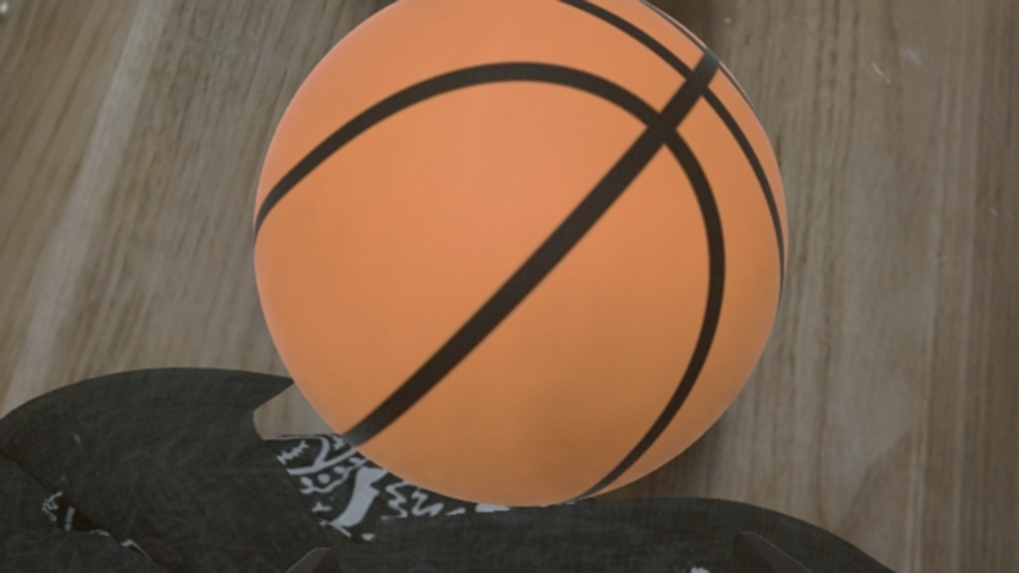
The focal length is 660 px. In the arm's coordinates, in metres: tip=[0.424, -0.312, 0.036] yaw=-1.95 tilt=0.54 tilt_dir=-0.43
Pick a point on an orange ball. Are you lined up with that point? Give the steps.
Orange ball: pixel (584, 325)
Going straight down, the gripper lands at: (520, 516)
Error right in the picture ≈ 0.009 m
Error up in the picture ≈ 0.038 m
Picture right, in the arm's axes = (cos(yaw), sin(yaw)) = (cos(-1.95), sin(-1.95)) = (-0.370, -0.929)
Picture up, in the arm's axes = (-sin(yaw), cos(yaw)) = (0.929, -0.370)
Move = error right × picture right + error up × picture up = 0.009 × (-0.370, -0.929) + 0.038 × (0.929, -0.370) = (0.032, -0.022) m
Target = tip + move = (0.424, -0.312) + (0.032, -0.022) = (0.456, -0.334) m
Length of the move = √(0.032² + (-0.022)²) = 0.039 m
Lined up (within 0.02 m)? 0.039 ≥ 0.02, so no
